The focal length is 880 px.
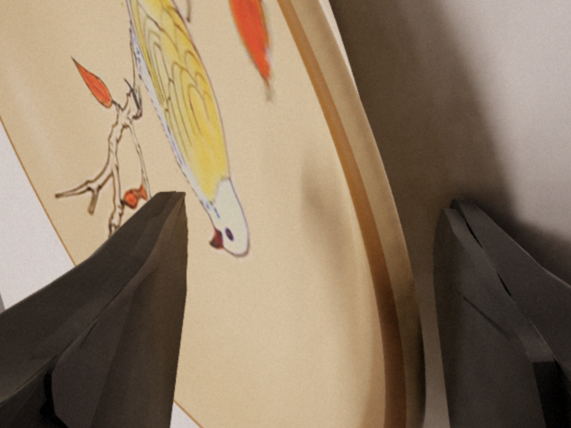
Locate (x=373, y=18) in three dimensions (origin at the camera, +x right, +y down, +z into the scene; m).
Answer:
(0.015, -0.033, 0.149)

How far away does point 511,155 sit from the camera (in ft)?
0.43

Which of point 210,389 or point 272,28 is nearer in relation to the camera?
point 272,28

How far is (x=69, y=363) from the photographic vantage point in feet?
0.28

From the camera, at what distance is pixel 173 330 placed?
0.469 ft

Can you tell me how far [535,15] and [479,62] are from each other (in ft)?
0.05

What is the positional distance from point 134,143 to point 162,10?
0.06 metres

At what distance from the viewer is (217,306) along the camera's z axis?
23.5 cm

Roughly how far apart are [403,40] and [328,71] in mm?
33

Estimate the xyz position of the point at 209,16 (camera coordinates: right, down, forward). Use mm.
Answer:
(-15, -39, 177)

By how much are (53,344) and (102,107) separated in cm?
17.9

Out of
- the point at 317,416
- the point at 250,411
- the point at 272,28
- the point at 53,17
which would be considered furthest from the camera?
the point at 53,17

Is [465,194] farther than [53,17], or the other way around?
[53,17]

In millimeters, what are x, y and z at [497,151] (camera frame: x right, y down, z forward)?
(33, -10, 134)

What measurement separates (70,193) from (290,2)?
0.18 metres

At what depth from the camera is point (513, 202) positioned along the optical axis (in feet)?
0.45

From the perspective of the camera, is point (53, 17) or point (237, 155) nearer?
point (237, 155)

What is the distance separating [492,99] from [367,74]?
0.03 metres

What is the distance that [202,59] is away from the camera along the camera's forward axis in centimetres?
18.7

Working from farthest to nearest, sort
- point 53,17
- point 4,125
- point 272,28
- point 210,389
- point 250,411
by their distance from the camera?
1. point 4,125
2. point 53,17
3. point 210,389
4. point 250,411
5. point 272,28

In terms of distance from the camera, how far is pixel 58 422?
0.08m

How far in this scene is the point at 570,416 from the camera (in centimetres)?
8.1

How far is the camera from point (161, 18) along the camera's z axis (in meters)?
0.20
